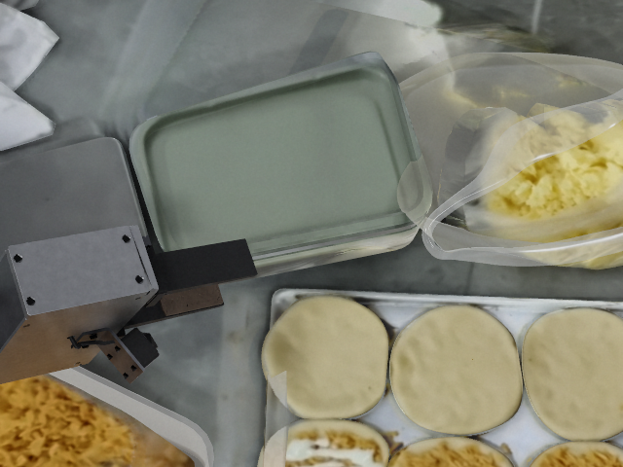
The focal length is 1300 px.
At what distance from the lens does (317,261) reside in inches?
40.20

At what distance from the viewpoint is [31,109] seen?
43.09 inches

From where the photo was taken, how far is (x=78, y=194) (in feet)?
3.472

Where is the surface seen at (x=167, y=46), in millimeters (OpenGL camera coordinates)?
(-125, 163, -1127)

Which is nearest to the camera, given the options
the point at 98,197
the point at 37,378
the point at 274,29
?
the point at 37,378

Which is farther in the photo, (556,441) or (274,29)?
(274,29)

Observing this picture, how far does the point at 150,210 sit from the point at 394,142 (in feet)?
0.644

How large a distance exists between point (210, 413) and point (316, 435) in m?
0.085

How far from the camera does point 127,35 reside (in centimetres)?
113.1

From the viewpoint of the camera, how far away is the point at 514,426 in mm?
999

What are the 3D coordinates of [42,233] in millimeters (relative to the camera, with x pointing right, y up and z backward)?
(-217, 0, -1046)

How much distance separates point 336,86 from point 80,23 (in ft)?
0.833

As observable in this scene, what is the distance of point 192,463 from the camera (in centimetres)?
98.0

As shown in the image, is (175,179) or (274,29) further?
(274,29)

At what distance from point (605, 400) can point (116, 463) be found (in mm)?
376

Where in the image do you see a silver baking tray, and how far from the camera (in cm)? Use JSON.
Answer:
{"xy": [397, 435], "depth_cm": 99.7}

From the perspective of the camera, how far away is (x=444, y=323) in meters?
1.022

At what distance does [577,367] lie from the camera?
1.007m
